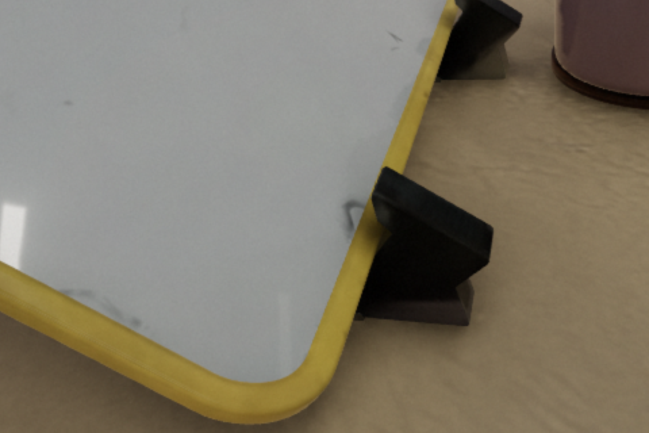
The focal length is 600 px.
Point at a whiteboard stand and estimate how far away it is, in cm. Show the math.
Location: (422, 284)
Edges: (417, 321), (435, 194)
Apparent size = √((435 − 417)² + (321 − 194)²) = 128 px
Actual size ≈ 3.4 cm
Depth = focal length × actual size ÷ apparent size = 600 × 3.4 ÷ 128 = 15.9 cm
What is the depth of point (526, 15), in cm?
30.6
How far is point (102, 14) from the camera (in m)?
0.15
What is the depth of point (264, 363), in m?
0.11
